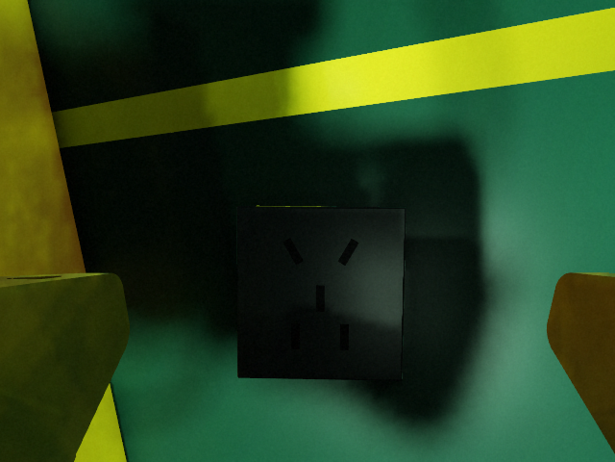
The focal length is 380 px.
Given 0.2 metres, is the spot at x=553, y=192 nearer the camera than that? yes
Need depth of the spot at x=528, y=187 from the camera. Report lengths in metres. 0.122
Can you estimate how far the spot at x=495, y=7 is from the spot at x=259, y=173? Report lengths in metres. 0.090
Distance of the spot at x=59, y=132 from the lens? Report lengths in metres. 0.124
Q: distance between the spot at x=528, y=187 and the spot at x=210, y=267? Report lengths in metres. 0.107
